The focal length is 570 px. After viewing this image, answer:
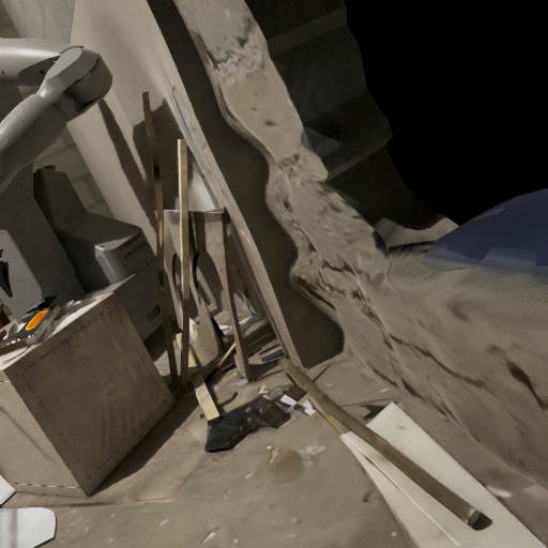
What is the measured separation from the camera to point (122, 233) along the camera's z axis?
1878mm

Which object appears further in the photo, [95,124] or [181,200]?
[95,124]

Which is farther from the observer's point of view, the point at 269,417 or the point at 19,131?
the point at 19,131

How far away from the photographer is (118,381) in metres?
1.26

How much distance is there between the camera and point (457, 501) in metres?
0.69

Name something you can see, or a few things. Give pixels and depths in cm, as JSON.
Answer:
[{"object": "leaning stick", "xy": [184, 346], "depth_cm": 140.4}, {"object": "dark wooden stick", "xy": [158, 223], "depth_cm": 141.7}, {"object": "brown stick", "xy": [358, 428], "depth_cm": 93.4}, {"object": "large box", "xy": [74, 415], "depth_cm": 116.4}, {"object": "wooden board", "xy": [208, 224], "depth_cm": 134.0}, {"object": "black irregular scrap", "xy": [242, 424], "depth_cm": 111.2}]

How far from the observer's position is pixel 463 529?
68.3 centimetres

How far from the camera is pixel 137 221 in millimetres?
2791

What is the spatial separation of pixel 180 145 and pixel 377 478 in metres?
0.85

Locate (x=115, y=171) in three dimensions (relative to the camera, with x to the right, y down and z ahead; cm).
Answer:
(-72.8, -46.8, 262.2)

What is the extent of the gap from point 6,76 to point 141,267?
0.69m

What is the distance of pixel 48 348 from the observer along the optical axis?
114.9 centimetres

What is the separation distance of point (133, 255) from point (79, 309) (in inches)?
22.97

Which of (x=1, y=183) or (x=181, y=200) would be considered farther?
(x=181, y=200)

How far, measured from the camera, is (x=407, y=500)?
0.77 metres

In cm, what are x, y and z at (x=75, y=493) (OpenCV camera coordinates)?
(-40.4, 44.8, 116.5)

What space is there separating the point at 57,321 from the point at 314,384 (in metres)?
0.58

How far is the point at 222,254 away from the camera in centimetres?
127.5
